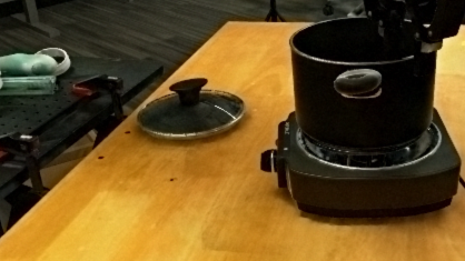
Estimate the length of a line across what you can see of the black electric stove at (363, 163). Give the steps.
Real size ≈ 22.3 cm
Edge pixels: (260, 166), (461, 161)
Size in pixels = √((461 − 260)² + (166 − 161)²) = 201 px
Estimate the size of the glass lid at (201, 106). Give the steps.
Real size ≈ 16.5 cm
Edge pixels: (137, 120), (241, 99)
Size in pixels = √((241 − 137)² + (120 − 99)²) = 106 px
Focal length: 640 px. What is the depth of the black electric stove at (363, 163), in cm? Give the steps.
Distance = focal length × real size / size in pixels = 640 × 22.3 / 201 = 71.0 cm
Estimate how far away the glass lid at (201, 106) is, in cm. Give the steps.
Distance = focal length × real size / size in pixels = 640 × 16.5 / 106 = 99.6 cm
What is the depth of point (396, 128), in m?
0.681
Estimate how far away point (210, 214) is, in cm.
74.8
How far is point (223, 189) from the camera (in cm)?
79.8
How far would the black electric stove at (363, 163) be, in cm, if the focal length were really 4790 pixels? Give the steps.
Distance = focal length × real size / size in pixels = 4790 × 22.3 / 201 = 531.4 cm
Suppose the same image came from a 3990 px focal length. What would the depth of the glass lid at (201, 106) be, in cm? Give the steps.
Distance = focal length × real size / size in pixels = 3990 × 16.5 / 106 = 621.1 cm
